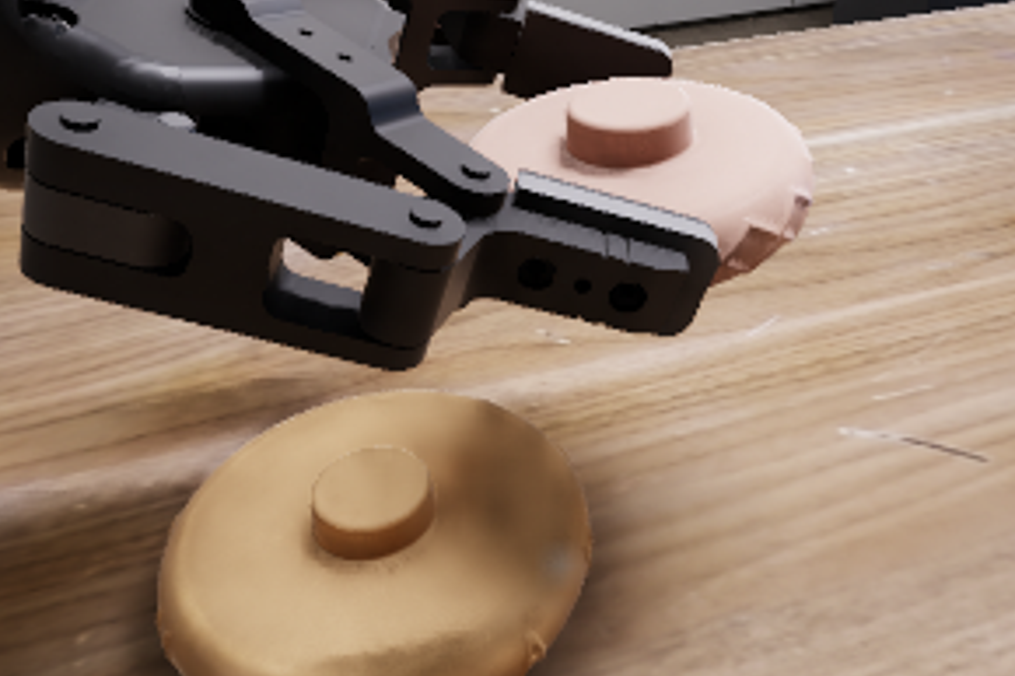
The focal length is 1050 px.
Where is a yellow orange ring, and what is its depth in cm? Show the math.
Position in the image: (393, 527)
Edge pixels: (161, 567), (588, 567)
Apparent span = 588 - 161 = 427 px
Actual span ≈ 8.9 cm
Depth = focal length * actual span / apparent span = 1050 * 8.9 / 427 = 21.9 cm
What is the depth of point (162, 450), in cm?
27.5
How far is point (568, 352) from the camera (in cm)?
30.8
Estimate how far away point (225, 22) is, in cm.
17.7
